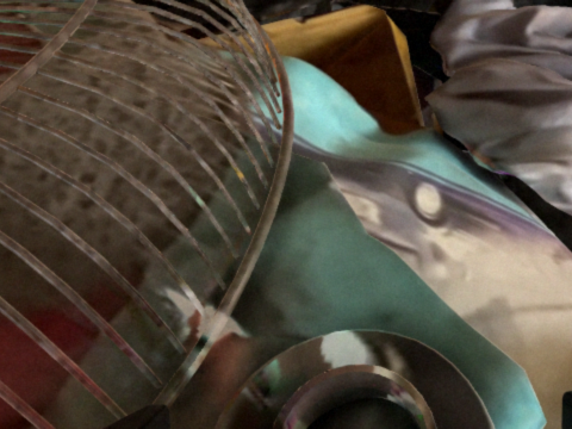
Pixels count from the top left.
Operator: Tell me the distance from the camera to the electric fan at 230,297.
Robot: 5.9 in
Operator: Using depth, how far is the electric fan at 230,297 from the thick ring at 304,386?
Robot: 1.7 in
Operator: How distant is the spot at 54,267 from the spot at 14,93?
Robot: 4.5 in
Operator: In three-dimensional space, how far apart are the spot at 144,386 and the spot at 509,112?
Robot: 8.6 in
